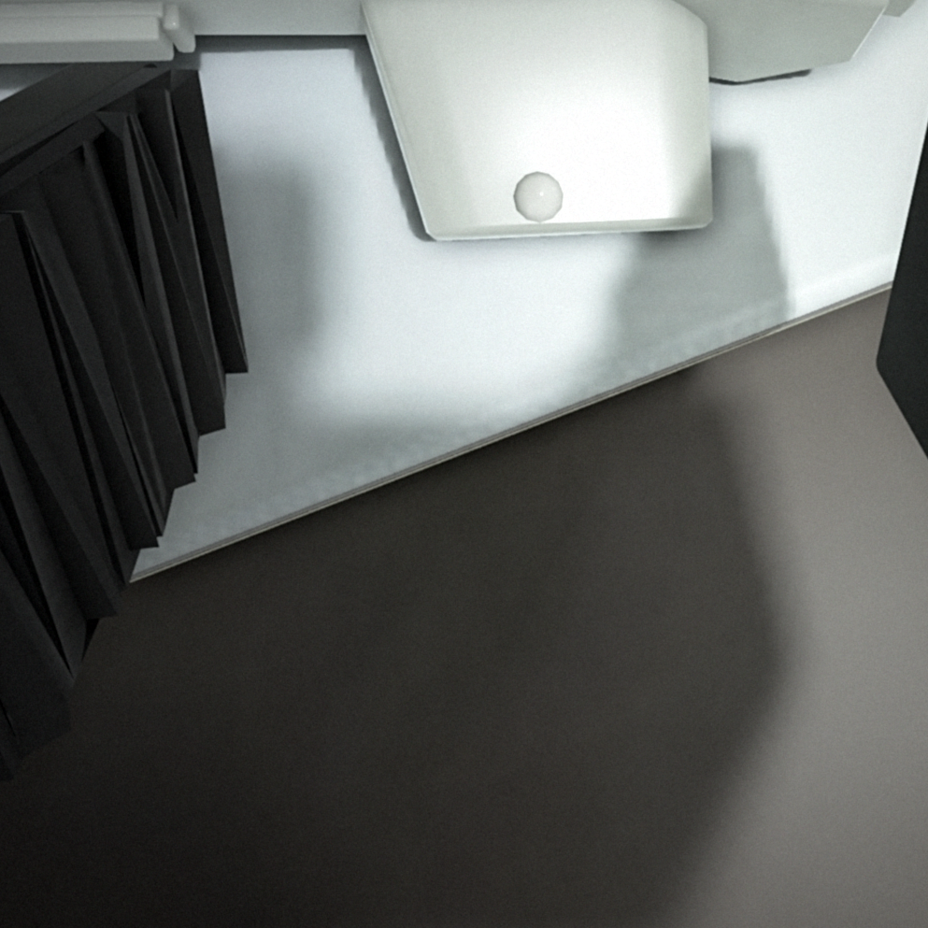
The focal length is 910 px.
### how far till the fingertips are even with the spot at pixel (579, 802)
0.5 centimetres.

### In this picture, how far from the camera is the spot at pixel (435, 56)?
10.3 centimetres.

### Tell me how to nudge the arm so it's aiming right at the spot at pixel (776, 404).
Right by 3.3 centimetres, down by 4.6 centimetres.

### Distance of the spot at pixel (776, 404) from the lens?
14.0 centimetres.

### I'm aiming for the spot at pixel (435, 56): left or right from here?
Left.

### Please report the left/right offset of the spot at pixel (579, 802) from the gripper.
Right by 0.2 centimetres.

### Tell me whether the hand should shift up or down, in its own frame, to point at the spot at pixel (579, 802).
Down.

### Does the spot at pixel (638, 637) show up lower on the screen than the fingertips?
Yes.

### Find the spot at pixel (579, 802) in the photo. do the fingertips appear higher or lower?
Higher.

